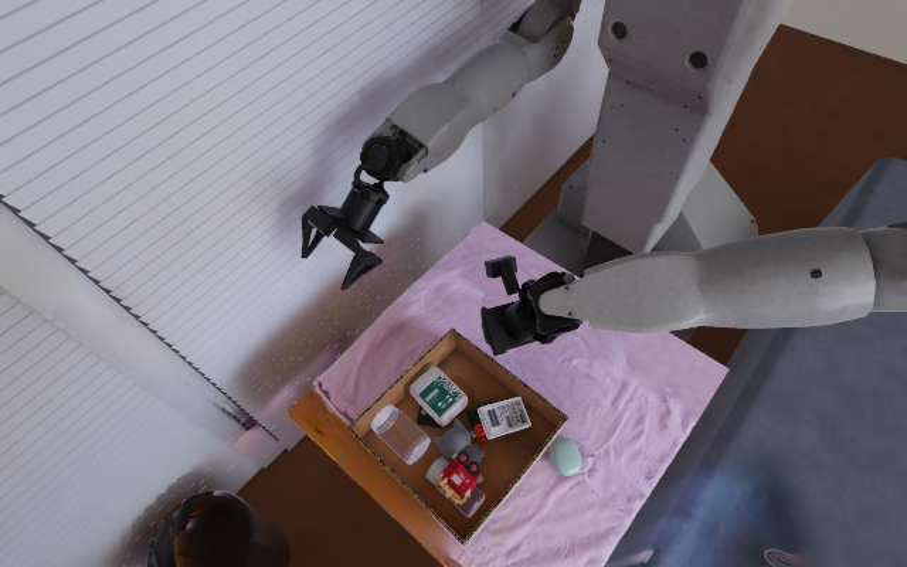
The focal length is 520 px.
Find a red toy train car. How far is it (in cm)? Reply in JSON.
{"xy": [455, 471], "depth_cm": 78.1}
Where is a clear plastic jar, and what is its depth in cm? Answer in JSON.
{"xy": [396, 431], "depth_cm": 83.4}
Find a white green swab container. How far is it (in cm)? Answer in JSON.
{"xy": [437, 399], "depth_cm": 86.2}
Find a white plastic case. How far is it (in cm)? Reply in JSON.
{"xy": [510, 414], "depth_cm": 86.2}
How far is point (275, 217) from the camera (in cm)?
91.8
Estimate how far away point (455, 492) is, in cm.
78.5
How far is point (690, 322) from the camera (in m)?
0.568
